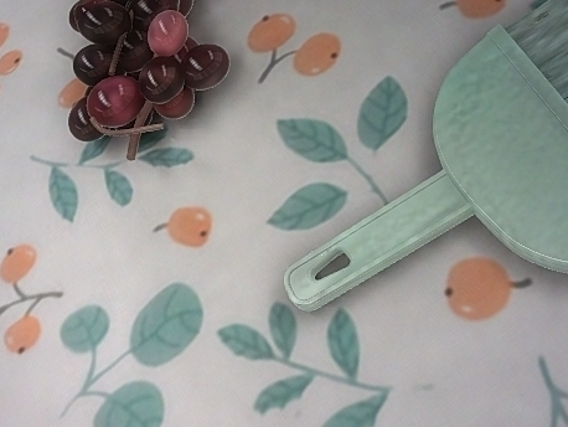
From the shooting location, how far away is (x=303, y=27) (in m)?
0.380

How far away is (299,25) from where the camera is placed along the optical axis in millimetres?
382

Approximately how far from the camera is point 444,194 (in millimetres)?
311

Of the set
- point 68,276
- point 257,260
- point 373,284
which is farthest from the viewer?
point 68,276

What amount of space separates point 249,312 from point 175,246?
0.047 meters

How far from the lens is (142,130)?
0.346 meters

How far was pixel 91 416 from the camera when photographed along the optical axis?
1.086 feet

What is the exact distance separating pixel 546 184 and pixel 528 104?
3.5cm

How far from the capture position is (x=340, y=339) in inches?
12.16

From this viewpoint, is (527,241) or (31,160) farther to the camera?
(31,160)

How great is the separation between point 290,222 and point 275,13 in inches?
4.37

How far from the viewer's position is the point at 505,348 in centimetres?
28.6

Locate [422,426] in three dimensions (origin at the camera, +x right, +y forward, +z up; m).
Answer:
(0.047, 0.285, -0.073)

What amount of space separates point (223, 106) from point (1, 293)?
129 millimetres

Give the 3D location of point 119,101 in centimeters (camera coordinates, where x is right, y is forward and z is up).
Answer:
(-7.0, 35.8, 4.8)

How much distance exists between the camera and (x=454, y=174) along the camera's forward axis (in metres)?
0.310

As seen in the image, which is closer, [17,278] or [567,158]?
[567,158]

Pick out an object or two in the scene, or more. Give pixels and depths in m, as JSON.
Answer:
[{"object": "green brush", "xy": [546, 108], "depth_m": 0.310}]
